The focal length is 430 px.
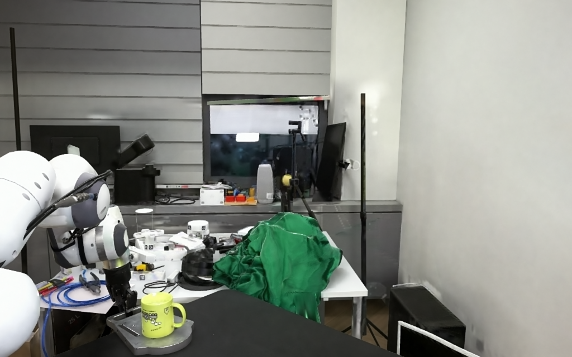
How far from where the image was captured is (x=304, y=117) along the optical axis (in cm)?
300.6

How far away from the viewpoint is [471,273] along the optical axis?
6.615 ft

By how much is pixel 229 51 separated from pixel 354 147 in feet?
3.436

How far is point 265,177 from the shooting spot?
273.5 centimetres

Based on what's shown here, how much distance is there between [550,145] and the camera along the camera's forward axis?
1516 mm

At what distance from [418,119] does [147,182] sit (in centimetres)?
169.7

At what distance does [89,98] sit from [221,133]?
881 mm

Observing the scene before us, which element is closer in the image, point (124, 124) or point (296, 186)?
point (296, 186)

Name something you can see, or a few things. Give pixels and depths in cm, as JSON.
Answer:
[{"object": "pliers", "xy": [94, 286], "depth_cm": 155.8}, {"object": "yellow mug", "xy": [155, 303], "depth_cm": 116.2}, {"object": "silver metal plate", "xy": [133, 340], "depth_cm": 115.2}]

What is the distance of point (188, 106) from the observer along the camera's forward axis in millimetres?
2886

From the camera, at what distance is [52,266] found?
2.679 metres

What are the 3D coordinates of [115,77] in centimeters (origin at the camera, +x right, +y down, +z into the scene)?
(-110.8, -65.7, 281.5)

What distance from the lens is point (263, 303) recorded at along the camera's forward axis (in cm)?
142.7

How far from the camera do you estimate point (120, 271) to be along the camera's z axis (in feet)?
4.116

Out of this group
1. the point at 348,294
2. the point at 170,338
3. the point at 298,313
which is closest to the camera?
the point at 170,338

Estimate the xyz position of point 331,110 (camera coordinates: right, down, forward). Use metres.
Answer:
(0.306, -0.457, 2.908)

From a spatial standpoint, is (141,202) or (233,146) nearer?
(141,202)

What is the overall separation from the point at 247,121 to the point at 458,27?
144.4 centimetres
